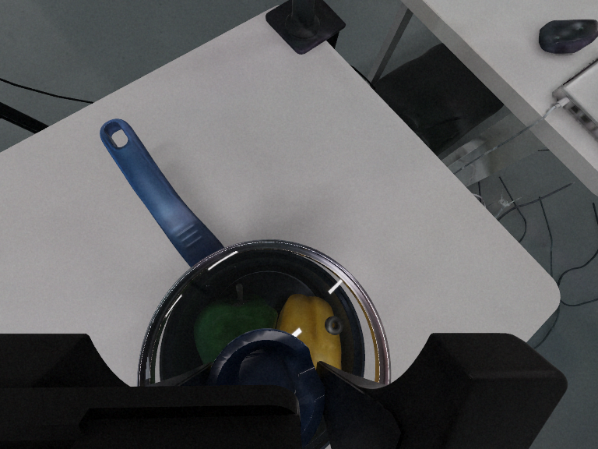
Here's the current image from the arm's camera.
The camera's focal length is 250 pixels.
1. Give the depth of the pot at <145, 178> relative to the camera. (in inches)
The depth is 8.4 in.
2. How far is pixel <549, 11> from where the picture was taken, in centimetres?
I'd say 46.3 cm.
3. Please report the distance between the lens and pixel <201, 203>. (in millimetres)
Somewhere near 315 mm.
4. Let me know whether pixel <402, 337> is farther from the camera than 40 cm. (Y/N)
N
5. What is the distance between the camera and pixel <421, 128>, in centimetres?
Close to 77.4 cm.
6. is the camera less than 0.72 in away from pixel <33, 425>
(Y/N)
N
